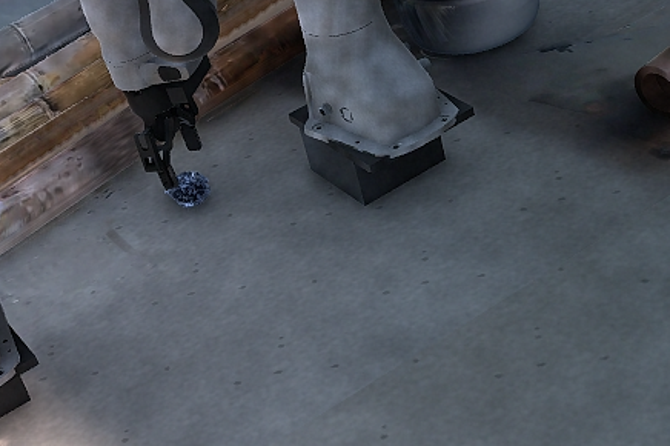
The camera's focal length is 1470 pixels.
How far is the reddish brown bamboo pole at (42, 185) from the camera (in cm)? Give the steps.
Actual span ≈ 7.5 cm
Opposite edges: (32, 170), (60, 213)
Span in the image = sqrt((60 - 32)^2 + (213 - 170)^2) = 51 px
Distance = focal length * actual span / span in the image = 1470 * 7.5 / 51 = 216.2 cm
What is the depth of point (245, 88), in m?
2.344
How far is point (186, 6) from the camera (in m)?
1.843
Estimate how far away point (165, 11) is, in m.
1.842
